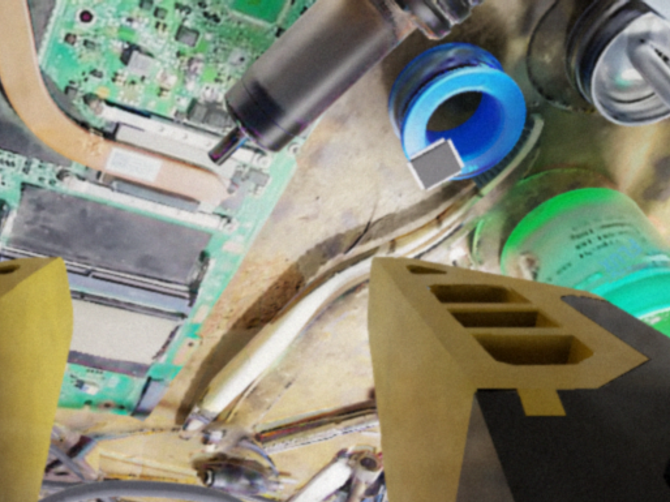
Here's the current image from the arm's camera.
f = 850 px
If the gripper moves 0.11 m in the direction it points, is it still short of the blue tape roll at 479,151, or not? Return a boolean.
true

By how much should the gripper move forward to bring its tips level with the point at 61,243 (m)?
about 0.129 m

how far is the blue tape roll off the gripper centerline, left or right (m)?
0.075 m to the right

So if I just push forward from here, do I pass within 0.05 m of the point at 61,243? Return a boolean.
false

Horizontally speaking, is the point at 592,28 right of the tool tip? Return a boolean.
true

